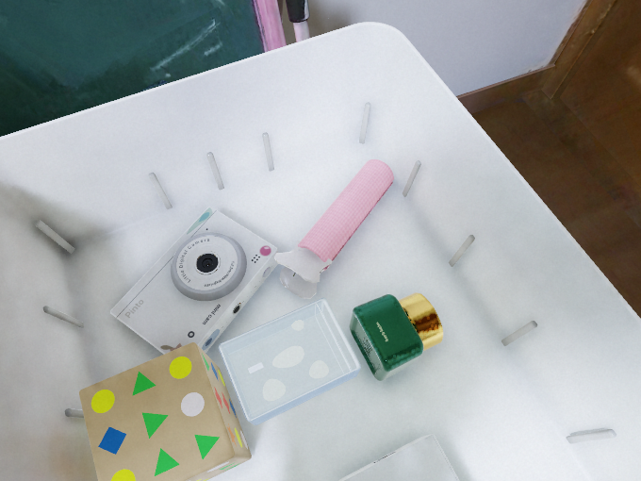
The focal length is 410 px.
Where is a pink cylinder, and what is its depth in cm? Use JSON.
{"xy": [371, 185], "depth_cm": 27.0}
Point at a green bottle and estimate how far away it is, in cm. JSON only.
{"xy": [387, 345], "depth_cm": 21.2}
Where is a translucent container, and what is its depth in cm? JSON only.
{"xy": [259, 376], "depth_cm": 21.5}
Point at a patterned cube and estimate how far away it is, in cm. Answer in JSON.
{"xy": [151, 449], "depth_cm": 17.7}
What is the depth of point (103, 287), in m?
0.269
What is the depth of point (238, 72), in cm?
23.1
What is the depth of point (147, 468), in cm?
17.4
